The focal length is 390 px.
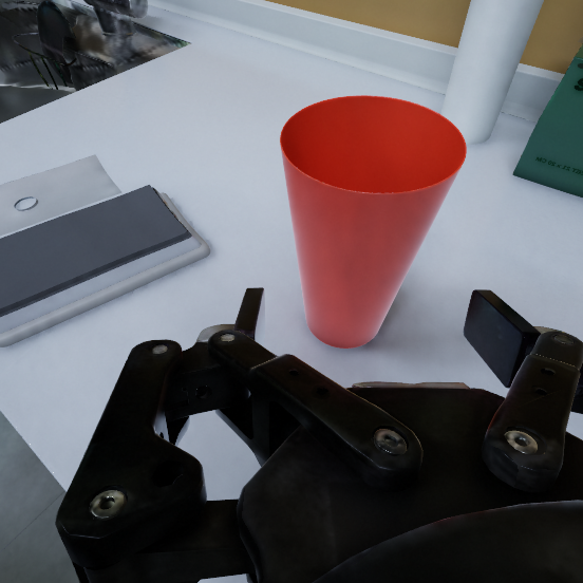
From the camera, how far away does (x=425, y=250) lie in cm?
34.8

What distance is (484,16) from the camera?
1.197ft

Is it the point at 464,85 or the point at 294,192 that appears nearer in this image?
the point at 294,192

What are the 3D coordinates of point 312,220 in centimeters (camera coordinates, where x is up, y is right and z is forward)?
(3.5, 1.0, 19.0)

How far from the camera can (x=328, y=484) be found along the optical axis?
71 mm

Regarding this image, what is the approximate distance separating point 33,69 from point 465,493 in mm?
1290

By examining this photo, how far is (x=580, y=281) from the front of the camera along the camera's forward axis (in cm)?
32.3

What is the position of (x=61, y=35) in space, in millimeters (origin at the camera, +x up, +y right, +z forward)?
(480, -431, 739)

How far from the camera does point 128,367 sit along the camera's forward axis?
9.9cm

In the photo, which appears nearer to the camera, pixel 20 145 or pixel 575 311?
pixel 575 311

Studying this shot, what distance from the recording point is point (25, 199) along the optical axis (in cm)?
40.1

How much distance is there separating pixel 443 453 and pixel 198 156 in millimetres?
435

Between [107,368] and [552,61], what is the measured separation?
0.57 metres

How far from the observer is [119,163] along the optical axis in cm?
44.0

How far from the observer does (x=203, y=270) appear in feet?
1.10

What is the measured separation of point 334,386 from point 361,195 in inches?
3.94

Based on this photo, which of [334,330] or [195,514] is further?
[334,330]

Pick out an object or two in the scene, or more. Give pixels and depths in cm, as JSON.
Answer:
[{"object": "red cup", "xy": [354, 182], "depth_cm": 25.2}, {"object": "dark grey rectangular slab", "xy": [99, 258], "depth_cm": 31.6}]
